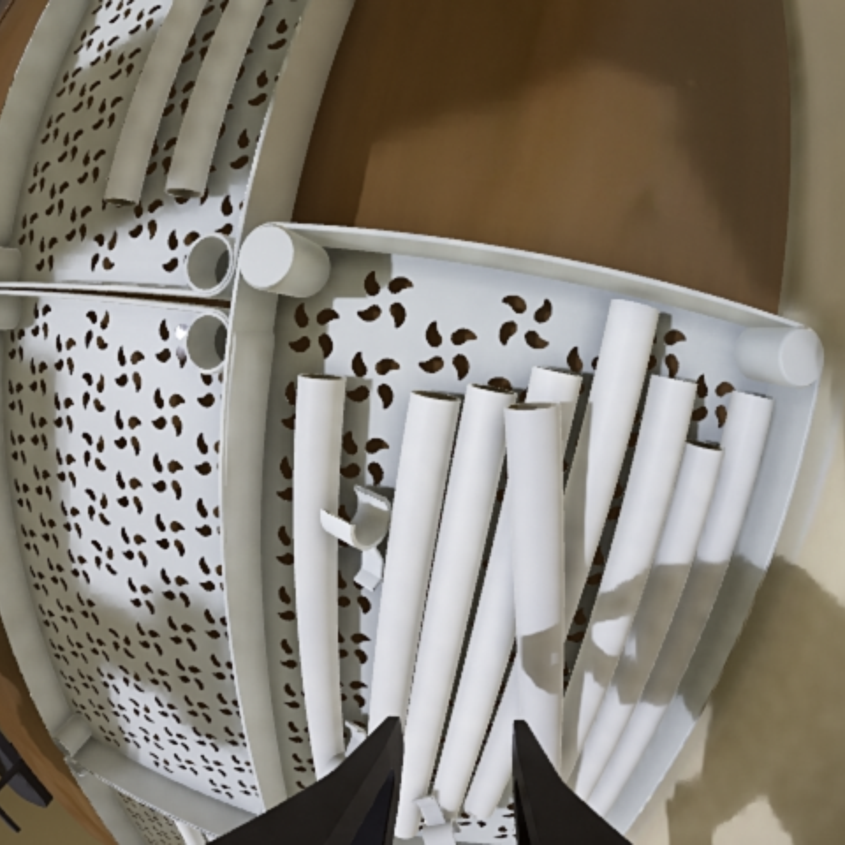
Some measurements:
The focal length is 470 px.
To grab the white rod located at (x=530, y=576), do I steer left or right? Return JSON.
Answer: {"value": "right"}
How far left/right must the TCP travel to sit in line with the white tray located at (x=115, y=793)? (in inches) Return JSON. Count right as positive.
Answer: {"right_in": -13.3}
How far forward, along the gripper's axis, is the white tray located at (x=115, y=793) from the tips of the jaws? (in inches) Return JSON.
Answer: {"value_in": 2.9}
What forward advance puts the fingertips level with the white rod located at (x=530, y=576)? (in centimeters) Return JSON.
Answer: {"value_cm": 4.2}
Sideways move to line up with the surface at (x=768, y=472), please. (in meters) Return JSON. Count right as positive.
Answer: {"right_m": 0.115}
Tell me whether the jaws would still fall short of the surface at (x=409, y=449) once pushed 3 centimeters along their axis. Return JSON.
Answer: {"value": true}
